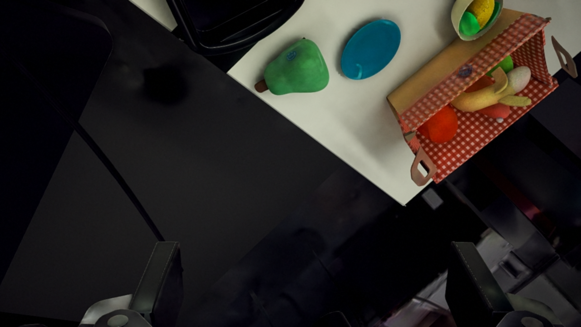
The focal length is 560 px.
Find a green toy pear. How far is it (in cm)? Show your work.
Location: (300, 64)
Edge pixels: (264, 69), (326, 64)
Size in pixels = sqrt((326 - 264)**2 + (69 - 64)**2) = 62 px
Actual size ~ 7.9 cm
Depth = focal length * actual size / size in pixels = 560 * 7.9 / 62 = 71.4 cm
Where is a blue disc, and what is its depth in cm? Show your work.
Location: (361, 58)
Edge pixels: (345, 75), (396, 24)
Size in pixels = sqrt((396 - 345)**2 + (75 - 24)**2) = 72 px
Actual size ~ 9.9 cm
Depth = focal length * actual size / size in pixels = 560 * 9.9 / 72 = 77.0 cm
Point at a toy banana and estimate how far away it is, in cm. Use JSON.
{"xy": [470, 103], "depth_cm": 85.5}
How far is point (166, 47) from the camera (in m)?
1.558
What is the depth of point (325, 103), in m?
0.837
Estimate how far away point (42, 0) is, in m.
0.545
